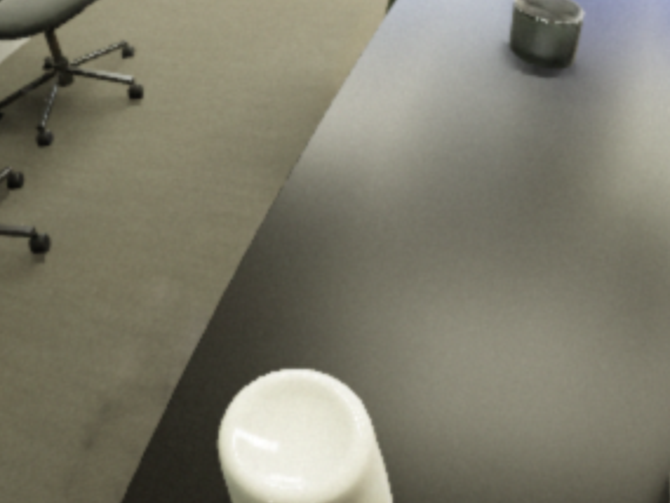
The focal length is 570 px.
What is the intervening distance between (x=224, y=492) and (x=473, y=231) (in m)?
0.252

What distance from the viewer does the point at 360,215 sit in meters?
0.429

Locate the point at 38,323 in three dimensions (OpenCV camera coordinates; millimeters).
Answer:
(-745, 166, 1295)

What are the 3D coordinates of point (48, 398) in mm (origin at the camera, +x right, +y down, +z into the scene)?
(-651, 319, 1148)

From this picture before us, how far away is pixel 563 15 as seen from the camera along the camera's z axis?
0.599m

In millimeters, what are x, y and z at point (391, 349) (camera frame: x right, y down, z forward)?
(35, 60, 347)

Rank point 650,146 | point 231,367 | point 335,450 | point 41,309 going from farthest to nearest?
point 41,309
point 650,146
point 231,367
point 335,450

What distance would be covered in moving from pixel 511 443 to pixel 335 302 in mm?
145

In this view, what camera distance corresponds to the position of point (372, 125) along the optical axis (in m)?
0.508

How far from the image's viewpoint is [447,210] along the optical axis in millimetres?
429

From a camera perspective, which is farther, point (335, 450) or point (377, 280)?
point (377, 280)

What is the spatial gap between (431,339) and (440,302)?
0.101ft

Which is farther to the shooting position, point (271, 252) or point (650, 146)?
point (650, 146)

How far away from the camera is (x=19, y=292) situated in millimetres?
1368

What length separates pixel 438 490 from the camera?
0.932 ft

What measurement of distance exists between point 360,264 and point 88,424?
961 millimetres

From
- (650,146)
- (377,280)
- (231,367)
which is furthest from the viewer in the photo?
(650,146)

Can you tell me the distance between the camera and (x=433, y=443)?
0.303 m

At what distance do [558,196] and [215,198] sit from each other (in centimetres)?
123.6

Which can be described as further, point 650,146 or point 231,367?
point 650,146

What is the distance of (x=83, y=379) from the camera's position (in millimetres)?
1179

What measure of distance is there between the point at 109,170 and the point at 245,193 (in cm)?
48.6

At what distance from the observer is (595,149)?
47.9cm
